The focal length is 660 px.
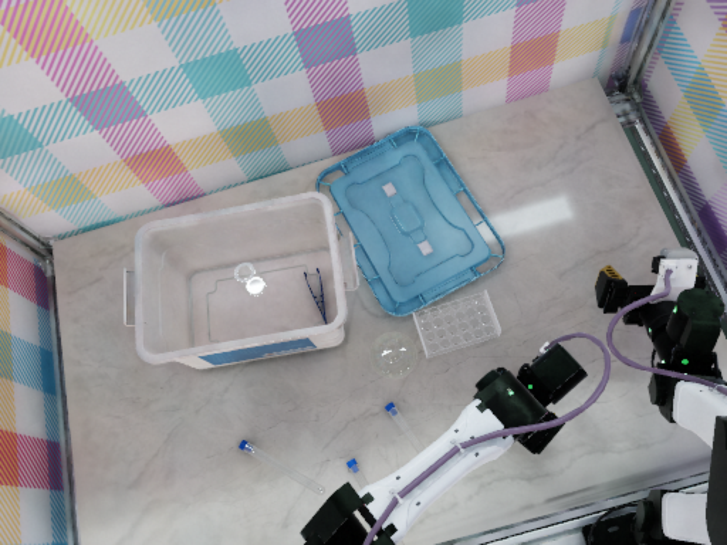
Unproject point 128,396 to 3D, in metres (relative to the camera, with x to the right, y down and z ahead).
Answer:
(-0.413, 0.218, 1.155)

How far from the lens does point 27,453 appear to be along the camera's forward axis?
1096 mm

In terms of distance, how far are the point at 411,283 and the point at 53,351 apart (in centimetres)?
69.7

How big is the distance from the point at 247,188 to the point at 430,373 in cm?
50.6

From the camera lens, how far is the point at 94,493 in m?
1.102

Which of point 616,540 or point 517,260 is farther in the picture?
point 517,260

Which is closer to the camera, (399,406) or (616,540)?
(616,540)

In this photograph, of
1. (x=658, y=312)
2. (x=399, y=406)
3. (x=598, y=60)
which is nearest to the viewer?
(x=658, y=312)

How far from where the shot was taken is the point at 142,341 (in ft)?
3.286

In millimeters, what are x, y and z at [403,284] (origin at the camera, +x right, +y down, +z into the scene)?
(72, 21, 1164)

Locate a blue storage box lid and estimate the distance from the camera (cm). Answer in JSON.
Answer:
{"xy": [403, 236], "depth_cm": 119.8}

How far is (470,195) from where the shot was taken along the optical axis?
1.201 metres

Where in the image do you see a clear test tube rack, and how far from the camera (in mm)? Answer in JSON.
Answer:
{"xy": [447, 331], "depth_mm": 1099}

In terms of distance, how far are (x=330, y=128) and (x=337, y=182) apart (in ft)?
0.339

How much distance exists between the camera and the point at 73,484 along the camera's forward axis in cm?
117.1

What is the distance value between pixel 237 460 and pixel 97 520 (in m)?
0.250

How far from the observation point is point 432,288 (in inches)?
45.38

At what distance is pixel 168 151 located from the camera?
115.0cm

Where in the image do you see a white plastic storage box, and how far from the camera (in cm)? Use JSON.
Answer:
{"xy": [175, 307], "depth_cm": 113.9}

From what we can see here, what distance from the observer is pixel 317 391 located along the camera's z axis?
1119 mm
